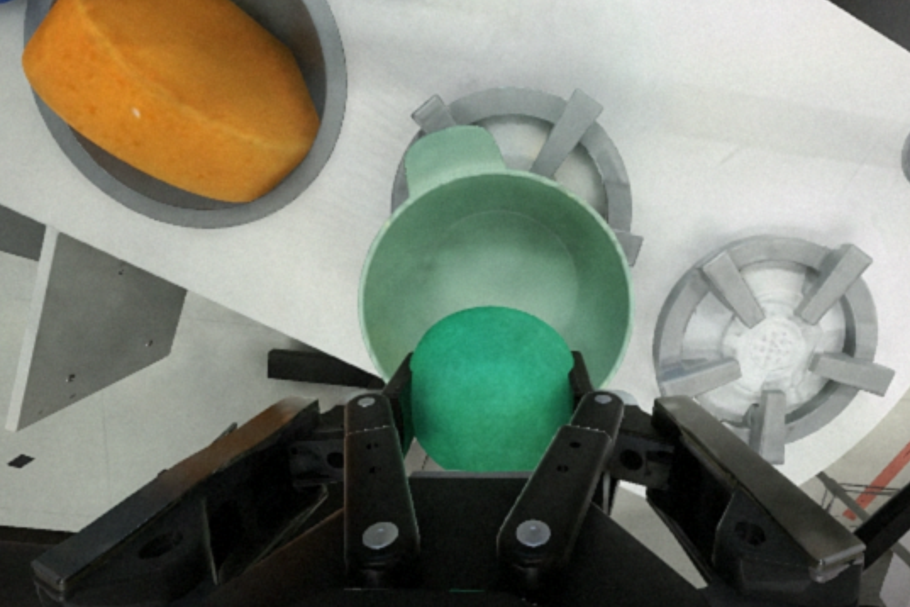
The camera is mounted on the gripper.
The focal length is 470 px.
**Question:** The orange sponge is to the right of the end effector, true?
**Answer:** No

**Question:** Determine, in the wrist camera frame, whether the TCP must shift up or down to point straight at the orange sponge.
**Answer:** Up

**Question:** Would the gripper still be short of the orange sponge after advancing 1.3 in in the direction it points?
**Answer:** Yes

